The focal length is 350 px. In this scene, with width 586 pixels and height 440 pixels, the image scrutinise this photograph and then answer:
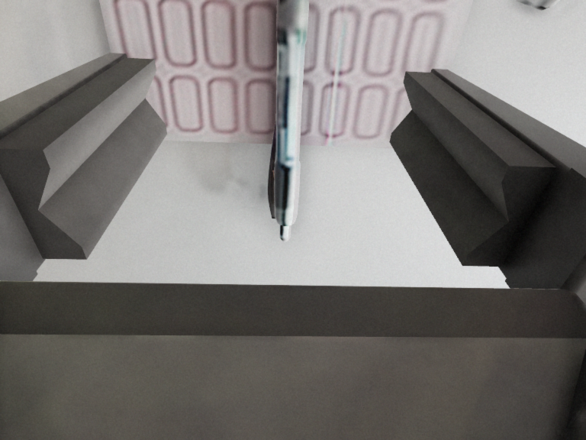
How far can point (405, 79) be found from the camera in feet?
0.32

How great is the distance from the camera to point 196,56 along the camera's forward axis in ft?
0.41

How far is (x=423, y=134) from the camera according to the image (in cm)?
9.4

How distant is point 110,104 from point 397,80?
0.10m

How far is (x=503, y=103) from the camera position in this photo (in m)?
0.08

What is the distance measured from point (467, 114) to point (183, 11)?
0.10 m

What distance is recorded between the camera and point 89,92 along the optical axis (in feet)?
0.23

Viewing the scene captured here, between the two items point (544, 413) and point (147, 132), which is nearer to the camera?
point (544, 413)

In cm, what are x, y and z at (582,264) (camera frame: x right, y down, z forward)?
(4.1, 0.6, 5.0)

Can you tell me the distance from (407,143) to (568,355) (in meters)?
0.08

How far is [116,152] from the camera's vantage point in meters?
0.08

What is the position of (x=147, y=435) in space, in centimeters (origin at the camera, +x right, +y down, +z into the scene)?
(-0.8, 1.2, 2.0)

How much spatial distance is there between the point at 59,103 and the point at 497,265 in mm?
87

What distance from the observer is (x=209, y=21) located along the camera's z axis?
0.393 feet

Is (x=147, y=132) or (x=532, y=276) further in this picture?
(x=147, y=132)

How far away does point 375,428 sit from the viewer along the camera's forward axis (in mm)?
21
